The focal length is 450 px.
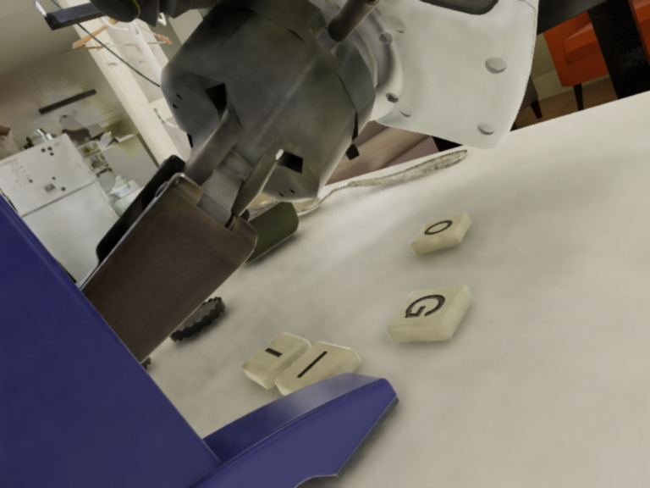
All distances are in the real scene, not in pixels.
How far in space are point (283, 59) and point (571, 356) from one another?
122mm

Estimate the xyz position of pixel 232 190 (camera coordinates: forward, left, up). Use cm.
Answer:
(13.3, 2.7, 1.6)

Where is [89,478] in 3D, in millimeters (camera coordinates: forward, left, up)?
(64, 33, -33)

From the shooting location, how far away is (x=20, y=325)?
0.204 ft

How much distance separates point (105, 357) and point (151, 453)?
0.054ft

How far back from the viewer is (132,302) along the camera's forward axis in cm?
12.4

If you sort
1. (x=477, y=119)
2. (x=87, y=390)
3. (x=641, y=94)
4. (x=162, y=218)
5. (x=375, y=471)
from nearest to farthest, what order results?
(x=87, y=390) < (x=375, y=471) < (x=162, y=218) < (x=477, y=119) < (x=641, y=94)

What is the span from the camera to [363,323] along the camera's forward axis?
0.485 ft

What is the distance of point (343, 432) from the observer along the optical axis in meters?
0.09

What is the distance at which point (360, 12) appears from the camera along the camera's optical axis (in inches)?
5.36

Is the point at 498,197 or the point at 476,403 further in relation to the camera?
the point at 498,197

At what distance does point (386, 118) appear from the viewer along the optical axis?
211mm

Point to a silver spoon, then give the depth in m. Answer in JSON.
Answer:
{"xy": [311, 205], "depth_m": 0.385}

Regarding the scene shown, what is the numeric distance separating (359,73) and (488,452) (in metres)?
0.13

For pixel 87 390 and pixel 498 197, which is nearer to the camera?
pixel 87 390

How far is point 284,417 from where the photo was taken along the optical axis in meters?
0.09

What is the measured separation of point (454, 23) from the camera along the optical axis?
0.14 metres

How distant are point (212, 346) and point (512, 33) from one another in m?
0.17
